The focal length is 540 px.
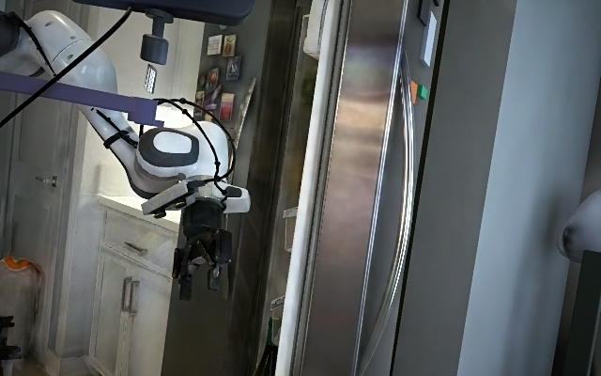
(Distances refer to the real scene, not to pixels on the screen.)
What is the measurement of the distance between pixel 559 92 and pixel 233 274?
1.066 m

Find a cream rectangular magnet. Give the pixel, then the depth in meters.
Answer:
(228,46), 1.792 meters

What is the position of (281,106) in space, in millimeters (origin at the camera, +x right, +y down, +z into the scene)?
(-62, -260, 1740)

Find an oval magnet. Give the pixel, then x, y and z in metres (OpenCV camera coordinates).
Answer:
(209, 86), at (-0.311, -0.347, 1.867)

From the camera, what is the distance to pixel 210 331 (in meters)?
1.770

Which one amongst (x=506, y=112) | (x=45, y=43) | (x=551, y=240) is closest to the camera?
(x=45, y=43)

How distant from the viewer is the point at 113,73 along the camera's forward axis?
1.072 m

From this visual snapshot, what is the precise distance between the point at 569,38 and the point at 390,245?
81.6 cm

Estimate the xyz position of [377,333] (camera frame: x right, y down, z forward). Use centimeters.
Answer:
(13.2, 24.6, 92.3)

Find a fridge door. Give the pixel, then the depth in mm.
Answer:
(338, 218), 936 mm

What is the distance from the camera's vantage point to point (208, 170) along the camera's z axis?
3.384ft

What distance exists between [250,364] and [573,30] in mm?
1369

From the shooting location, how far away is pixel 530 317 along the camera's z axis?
4.868 feet

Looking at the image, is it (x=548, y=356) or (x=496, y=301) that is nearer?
(x=496, y=301)

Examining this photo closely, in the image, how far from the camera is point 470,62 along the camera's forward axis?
47.92 inches

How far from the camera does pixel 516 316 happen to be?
4.613 feet

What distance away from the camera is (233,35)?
1776 mm

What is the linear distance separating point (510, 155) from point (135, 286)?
172.5 centimetres

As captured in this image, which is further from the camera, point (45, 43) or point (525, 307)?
point (525, 307)

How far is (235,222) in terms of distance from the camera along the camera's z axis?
1721 mm
